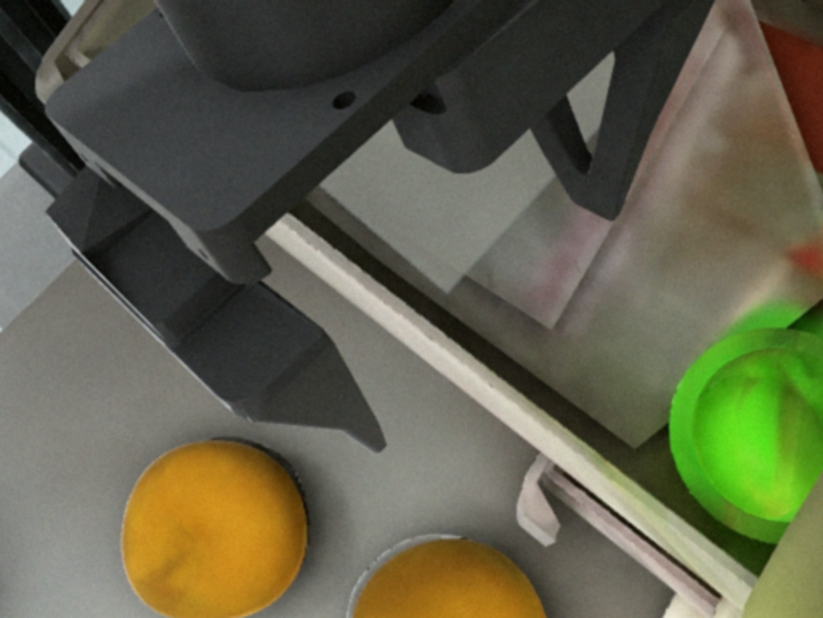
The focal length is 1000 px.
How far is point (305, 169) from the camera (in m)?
0.152
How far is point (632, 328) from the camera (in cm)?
36.3
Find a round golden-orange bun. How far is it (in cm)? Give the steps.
Location: (204, 544)
Endpoints: (121, 529), (310, 529)
Apparent size = 310 − 121 = 189 px
Actual size ≈ 8.7 cm
Depth = focal length × actual size / apparent size = 1000 × 8.7 / 189 = 46.0 cm
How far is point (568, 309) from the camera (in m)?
0.365
